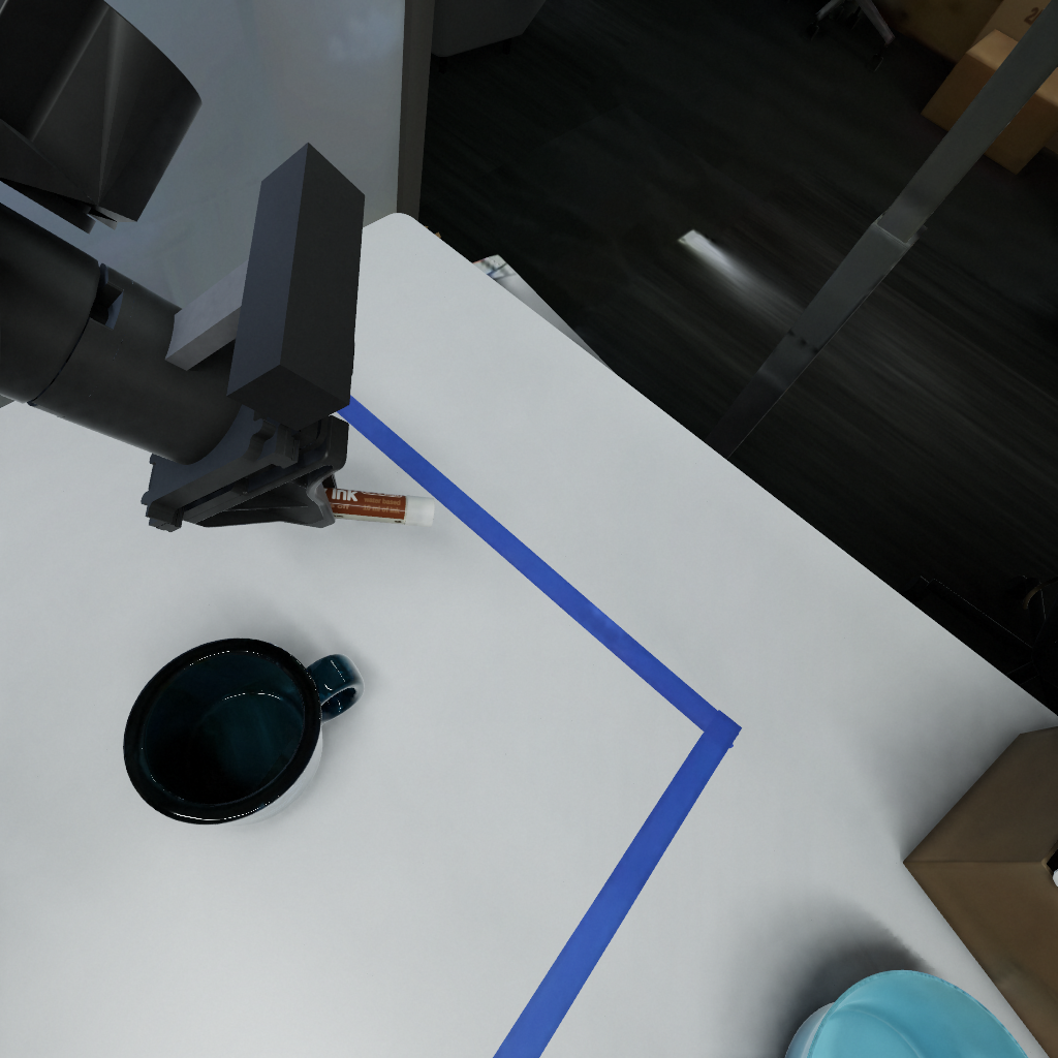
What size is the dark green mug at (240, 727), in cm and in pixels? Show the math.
Real span ≈ 10.3 cm
Edges: (224, 825), (256, 639)
Apparent span = √((256 − 224)² + (825 − 639)²) = 189 px
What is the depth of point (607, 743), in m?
0.498
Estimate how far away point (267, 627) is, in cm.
48.3
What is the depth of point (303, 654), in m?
0.480
